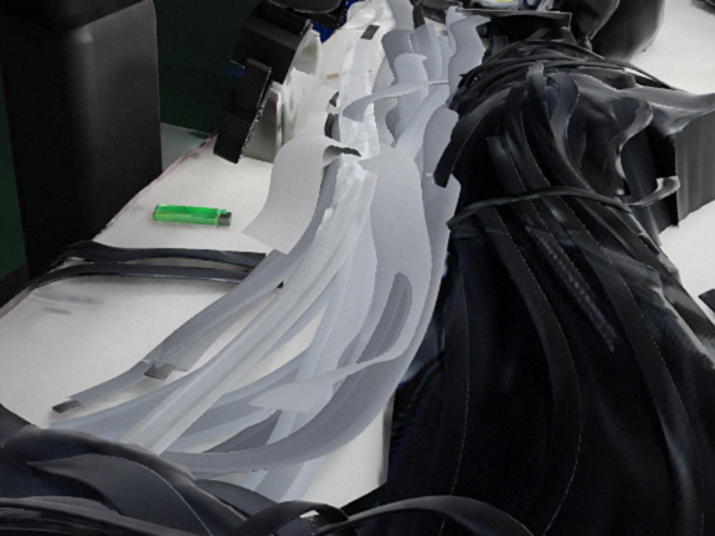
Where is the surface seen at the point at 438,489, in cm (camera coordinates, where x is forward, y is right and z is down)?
(65.2, 5.6, 15.3)

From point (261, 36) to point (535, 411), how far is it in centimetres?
41.1

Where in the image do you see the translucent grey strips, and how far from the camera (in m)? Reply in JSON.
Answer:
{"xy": [313, 274], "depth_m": 0.784}

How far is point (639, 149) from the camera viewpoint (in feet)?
3.41

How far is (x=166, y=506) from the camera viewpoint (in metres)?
0.46

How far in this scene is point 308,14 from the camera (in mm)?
765

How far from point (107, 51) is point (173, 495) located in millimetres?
796

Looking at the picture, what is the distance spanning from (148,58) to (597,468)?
839 mm

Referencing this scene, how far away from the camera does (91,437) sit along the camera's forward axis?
597 millimetres

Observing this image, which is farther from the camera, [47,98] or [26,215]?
[26,215]

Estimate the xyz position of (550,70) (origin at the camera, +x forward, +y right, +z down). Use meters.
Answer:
(1.238, 0.253, -0.259)

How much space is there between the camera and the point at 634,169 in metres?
1.02

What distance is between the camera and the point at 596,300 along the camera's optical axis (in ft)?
2.60

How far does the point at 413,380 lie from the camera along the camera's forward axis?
0.76 metres

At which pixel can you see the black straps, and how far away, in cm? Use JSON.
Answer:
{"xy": [103, 258], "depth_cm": 88.9}

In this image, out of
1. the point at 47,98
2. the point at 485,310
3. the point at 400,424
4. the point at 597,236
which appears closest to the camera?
the point at 400,424

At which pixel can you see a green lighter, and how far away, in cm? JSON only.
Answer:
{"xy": [191, 217], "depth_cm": 97.4}

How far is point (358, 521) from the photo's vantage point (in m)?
0.45

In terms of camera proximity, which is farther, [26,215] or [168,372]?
[26,215]

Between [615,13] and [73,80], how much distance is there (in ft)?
2.65
